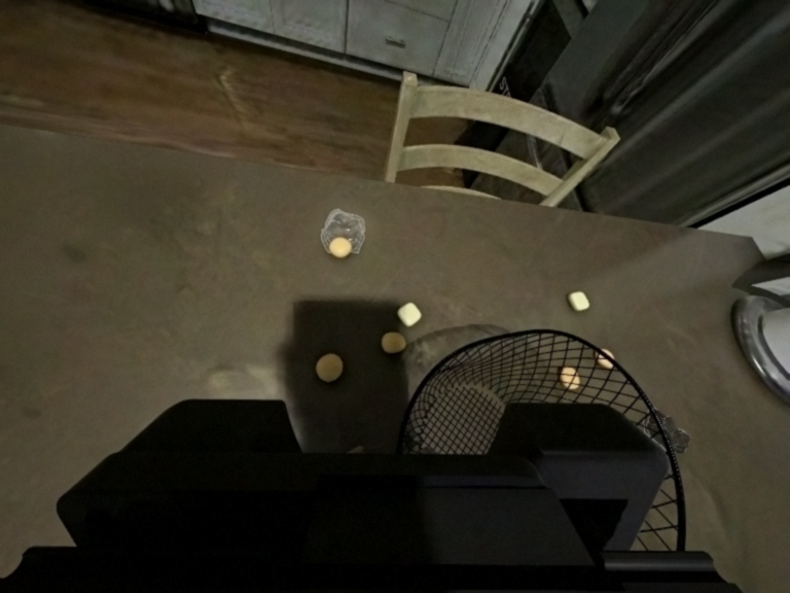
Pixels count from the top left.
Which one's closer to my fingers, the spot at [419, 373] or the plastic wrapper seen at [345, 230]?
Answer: spot at [419, 373]
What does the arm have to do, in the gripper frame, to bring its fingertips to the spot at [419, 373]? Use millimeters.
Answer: right by 26 / down by 37 / forward by 125
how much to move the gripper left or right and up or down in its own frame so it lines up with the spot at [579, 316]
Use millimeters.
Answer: right by 248 / down by 14
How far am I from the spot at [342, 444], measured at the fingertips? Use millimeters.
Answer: 111
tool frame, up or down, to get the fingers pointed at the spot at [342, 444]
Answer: down
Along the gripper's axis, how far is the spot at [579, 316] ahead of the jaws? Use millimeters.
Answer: 217
